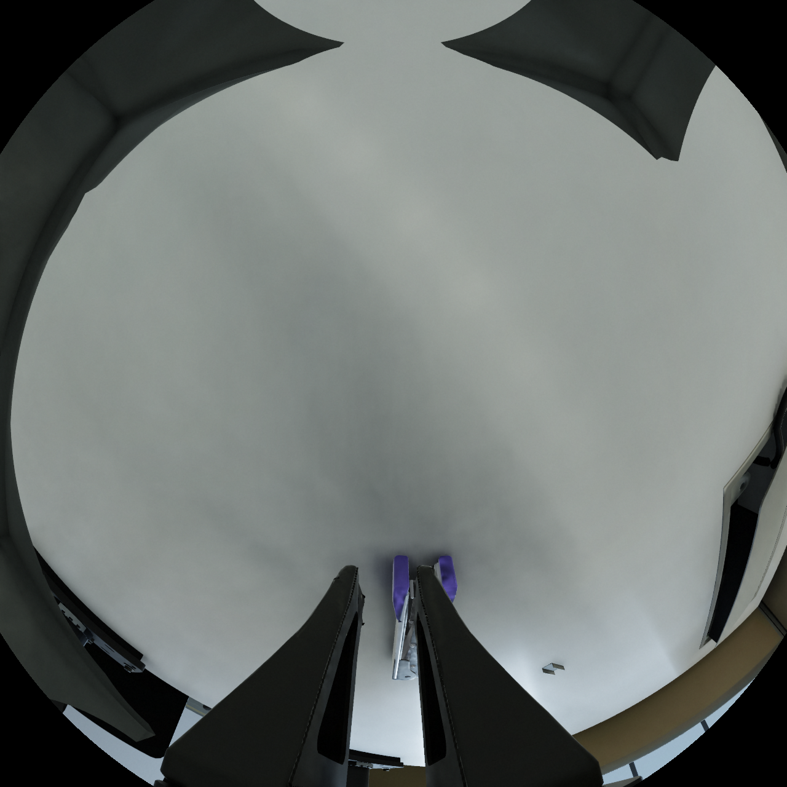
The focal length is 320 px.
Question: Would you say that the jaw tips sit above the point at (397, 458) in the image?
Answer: no

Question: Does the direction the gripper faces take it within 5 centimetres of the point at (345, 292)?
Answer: no

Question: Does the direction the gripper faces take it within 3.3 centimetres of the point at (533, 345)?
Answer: no

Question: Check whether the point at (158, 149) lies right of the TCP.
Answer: no

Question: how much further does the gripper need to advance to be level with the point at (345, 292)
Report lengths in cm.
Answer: 2.8 centimetres

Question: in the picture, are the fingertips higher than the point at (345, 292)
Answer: no

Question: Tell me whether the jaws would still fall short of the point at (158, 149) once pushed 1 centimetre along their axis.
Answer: yes

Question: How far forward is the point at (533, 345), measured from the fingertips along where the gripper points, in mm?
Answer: 27 millimetres

